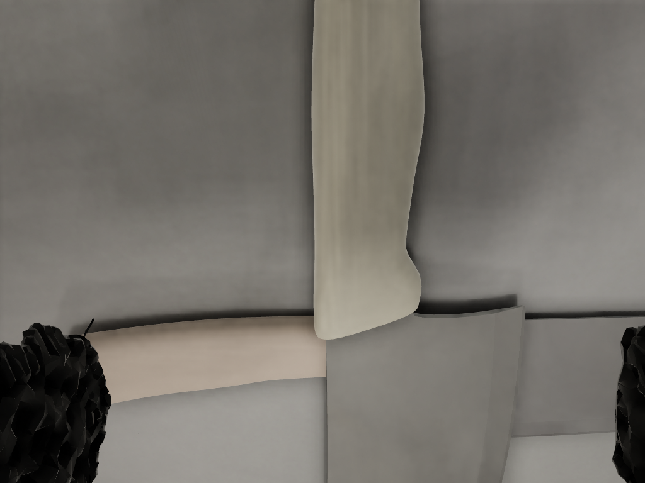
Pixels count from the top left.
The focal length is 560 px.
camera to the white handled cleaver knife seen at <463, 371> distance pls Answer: The depth is 17.8 centimetres.
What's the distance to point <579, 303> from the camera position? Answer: Roughly 17.9 centimetres from the viewpoint.
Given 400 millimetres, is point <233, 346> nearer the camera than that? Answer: Yes.
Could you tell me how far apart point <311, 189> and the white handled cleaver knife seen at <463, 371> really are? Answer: It's about 7.6 centimetres.
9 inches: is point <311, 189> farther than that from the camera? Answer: No.
